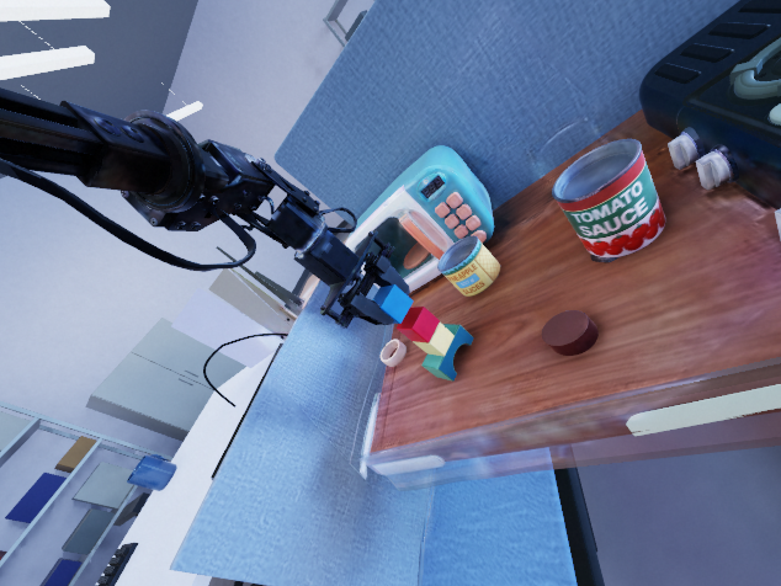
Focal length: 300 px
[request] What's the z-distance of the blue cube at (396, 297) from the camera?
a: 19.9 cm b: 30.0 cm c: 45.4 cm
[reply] b: 30.0 cm
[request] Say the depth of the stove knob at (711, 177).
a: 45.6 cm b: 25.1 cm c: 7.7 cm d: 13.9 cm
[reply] b: 25.1 cm
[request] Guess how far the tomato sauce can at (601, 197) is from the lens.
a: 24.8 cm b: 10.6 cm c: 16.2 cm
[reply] a: 24.8 cm
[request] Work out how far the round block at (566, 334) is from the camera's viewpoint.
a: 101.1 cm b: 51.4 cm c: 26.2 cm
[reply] c: 26.2 cm
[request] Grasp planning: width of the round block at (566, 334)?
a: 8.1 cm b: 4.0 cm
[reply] b: 4.0 cm
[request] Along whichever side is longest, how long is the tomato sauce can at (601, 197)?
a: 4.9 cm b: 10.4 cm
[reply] b: 10.4 cm
